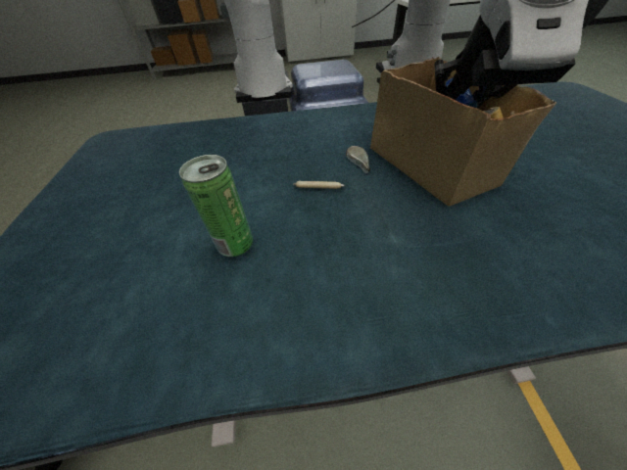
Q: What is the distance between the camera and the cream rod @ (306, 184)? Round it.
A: 19 inches
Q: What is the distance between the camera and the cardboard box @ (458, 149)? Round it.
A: 15 inches
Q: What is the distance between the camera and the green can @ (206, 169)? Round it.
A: 12 inches
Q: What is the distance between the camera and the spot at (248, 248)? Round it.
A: 16 inches
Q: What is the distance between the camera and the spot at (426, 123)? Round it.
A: 16 inches
